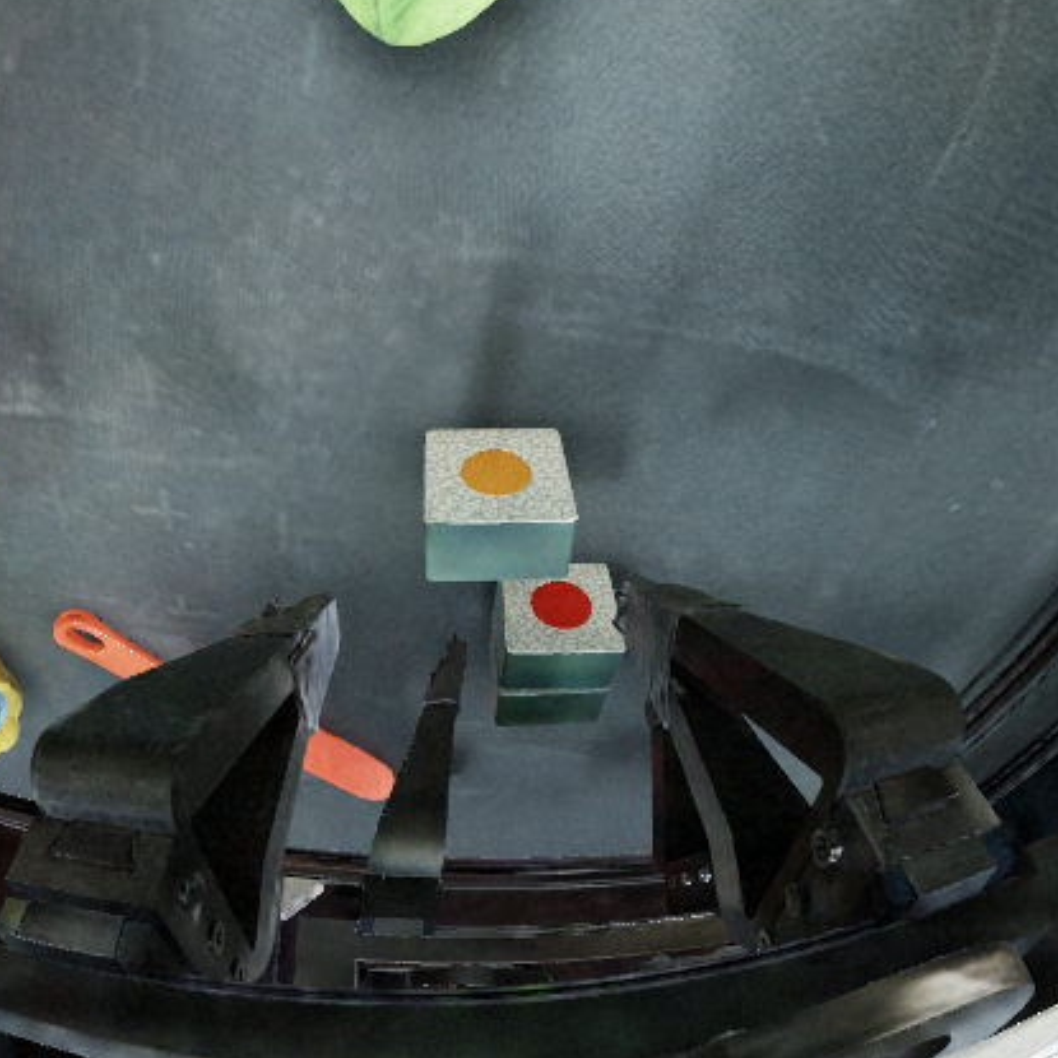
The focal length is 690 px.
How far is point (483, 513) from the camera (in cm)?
16.5
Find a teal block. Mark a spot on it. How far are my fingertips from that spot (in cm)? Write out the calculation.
Where the fingertips would meet: pixel (474, 598), depth ≈ 14.6 cm
Teal block: pixel (495, 483), depth ≈ 17.4 cm
Ahead = object depth - fingertip depth = 17.4 - 14.6 = 2.8 cm
Right of the fingertips ≈ 0.6 cm
Down from the fingertips ≈ -2.4 cm
Distance = sqrt(ahead^2 + right^2 + down^2) = sqrt(2.8^2 + 0.6^2 + (-2.4)^2) = 3.7 cm
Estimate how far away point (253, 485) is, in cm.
20.4
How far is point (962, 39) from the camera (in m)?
0.115
